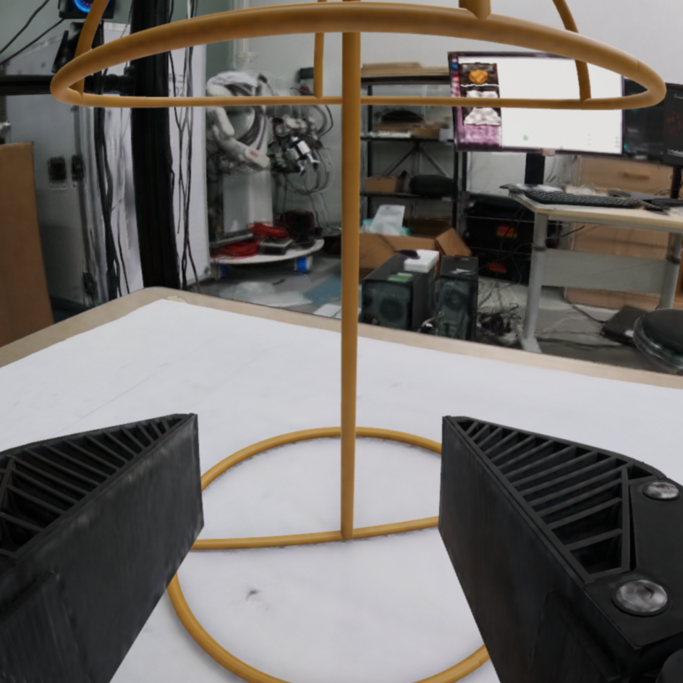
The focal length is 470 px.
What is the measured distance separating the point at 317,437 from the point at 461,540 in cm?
18.9

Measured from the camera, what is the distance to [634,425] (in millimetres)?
254

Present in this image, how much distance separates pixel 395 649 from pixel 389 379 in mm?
200

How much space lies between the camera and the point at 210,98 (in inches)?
6.50

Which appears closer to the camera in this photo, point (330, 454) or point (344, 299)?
point (344, 299)

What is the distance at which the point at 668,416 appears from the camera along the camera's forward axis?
0.258m

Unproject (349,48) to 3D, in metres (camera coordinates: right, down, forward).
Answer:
(0.002, -0.081, 0.113)

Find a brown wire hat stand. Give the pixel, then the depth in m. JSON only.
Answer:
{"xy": [478, 13], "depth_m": 0.044}

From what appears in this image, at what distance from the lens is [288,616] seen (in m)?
0.156

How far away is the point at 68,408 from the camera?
278 mm

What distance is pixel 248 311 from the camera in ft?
1.652

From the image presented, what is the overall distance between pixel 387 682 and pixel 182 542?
10.1cm

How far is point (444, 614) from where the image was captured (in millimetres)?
155

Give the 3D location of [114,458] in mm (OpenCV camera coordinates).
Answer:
(-35, 19, 66)

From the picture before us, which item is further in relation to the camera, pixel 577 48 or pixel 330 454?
pixel 330 454

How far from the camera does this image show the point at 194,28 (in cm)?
4.7

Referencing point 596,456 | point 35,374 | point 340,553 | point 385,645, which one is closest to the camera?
point 596,456

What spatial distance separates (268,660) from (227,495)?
0.092 meters
